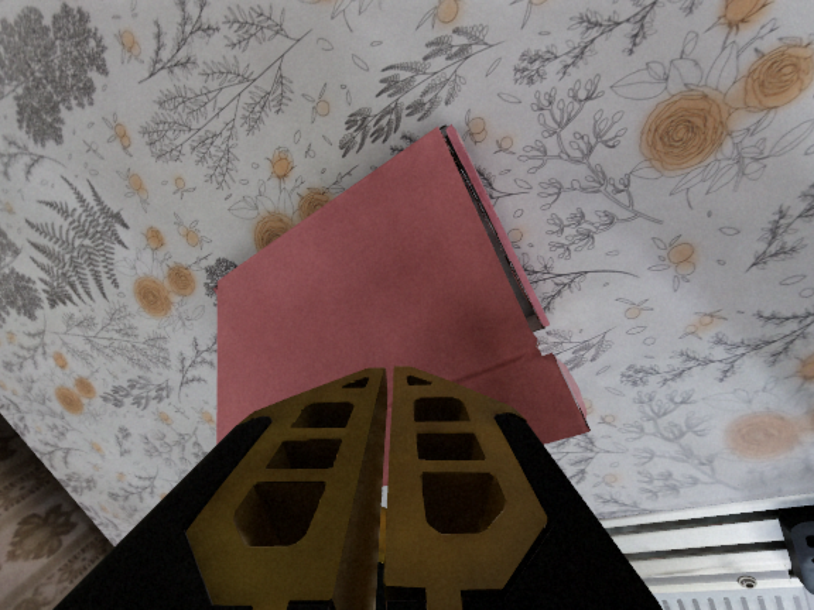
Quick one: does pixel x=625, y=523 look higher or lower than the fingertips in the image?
lower
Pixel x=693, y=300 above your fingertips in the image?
yes
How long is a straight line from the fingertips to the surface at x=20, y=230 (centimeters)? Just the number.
43.0
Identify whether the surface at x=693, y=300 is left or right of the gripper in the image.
right
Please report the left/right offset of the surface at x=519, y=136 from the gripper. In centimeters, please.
7.0 right
